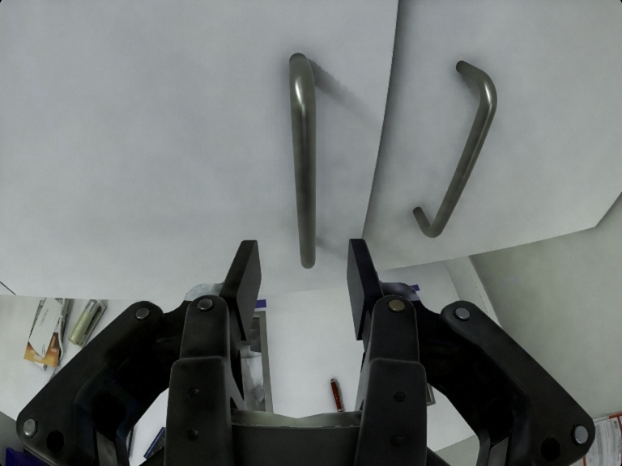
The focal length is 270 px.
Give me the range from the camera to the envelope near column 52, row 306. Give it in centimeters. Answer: 63.2 cm.
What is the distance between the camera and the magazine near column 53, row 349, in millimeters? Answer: 535 mm.
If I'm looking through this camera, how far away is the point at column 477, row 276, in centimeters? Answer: 64.5 cm.
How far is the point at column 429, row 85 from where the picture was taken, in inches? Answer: 4.2 in.
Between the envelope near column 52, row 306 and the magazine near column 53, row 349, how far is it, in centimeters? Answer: 18.1 cm.
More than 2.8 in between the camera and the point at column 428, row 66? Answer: Yes.
